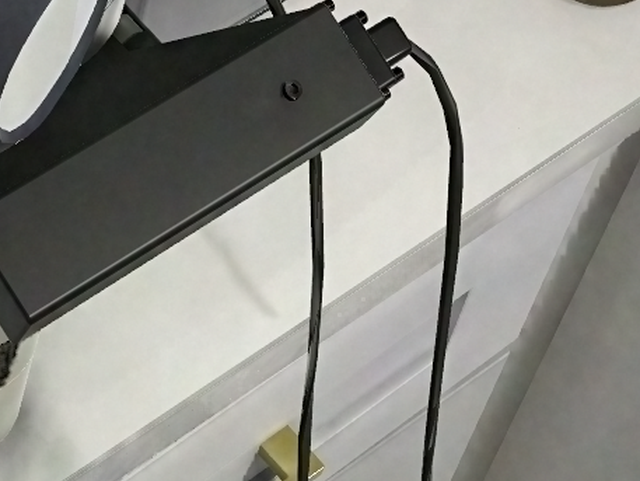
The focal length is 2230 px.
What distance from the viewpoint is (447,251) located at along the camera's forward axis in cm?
70.9

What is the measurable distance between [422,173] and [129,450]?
0.186m

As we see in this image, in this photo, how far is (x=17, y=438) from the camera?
0.872 m

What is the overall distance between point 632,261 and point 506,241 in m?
0.201

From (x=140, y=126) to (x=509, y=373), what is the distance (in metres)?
0.739

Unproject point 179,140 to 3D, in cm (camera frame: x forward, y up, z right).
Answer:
(64.1, 2.9, -4.0)

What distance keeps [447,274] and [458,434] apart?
1.896 feet

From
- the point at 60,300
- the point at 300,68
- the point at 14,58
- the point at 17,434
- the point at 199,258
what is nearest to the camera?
the point at 14,58

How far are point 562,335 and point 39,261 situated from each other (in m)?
0.769

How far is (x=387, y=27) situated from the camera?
0.688 metres

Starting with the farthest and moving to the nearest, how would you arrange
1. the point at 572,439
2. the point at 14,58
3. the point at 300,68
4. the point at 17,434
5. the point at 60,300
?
the point at 572,439 > the point at 17,434 > the point at 300,68 > the point at 60,300 > the point at 14,58

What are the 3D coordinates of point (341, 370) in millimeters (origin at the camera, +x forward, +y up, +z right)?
(1034, -60, 10)

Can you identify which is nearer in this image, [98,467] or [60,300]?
[60,300]

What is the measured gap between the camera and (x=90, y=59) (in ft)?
2.148

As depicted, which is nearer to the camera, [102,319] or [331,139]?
[331,139]

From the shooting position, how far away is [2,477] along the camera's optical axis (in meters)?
0.861

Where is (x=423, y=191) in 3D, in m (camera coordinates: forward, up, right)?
(0.968, 0.021, 0.045)

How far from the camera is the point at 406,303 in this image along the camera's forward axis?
1.030 meters

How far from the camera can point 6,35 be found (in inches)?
19.70

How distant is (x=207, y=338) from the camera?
910 mm

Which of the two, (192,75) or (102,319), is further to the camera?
(102,319)

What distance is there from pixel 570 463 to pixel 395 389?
325 mm

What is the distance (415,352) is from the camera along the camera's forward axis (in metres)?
1.125
